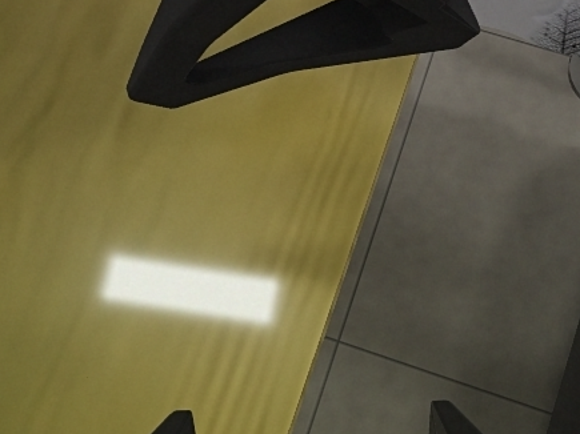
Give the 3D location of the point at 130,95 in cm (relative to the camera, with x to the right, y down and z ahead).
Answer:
(-3.8, -2.9, 15.6)

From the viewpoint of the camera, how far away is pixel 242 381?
232mm

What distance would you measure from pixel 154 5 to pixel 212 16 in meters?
0.177

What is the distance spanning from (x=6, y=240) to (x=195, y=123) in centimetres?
8.5

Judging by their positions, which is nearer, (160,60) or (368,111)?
(160,60)

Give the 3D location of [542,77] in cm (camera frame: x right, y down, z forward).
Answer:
(43.7, -24.2, 108.0)

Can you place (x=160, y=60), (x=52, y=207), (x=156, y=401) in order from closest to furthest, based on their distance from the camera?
(x=160, y=60) < (x=156, y=401) < (x=52, y=207)

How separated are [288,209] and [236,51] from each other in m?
0.106

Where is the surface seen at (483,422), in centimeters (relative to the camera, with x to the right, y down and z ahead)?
(28.1, 30.0, 91.7)

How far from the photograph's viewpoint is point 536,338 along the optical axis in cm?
94.8

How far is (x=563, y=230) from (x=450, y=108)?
10.84 inches

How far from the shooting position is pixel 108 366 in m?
0.237

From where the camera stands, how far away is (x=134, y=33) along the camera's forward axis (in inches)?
10.98

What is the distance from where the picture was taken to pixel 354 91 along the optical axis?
26.5 centimetres

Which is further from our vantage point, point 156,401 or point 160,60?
point 156,401

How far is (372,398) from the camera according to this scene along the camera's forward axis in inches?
36.86

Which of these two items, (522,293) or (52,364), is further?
(522,293)

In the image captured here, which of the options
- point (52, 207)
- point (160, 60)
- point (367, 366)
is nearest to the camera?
point (160, 60)

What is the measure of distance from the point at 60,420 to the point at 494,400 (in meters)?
0.816

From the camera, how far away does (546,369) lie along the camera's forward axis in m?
0.934

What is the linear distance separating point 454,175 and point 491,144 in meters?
0.086

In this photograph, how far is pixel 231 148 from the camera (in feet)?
0.854

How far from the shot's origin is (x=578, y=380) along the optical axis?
0.830 meters
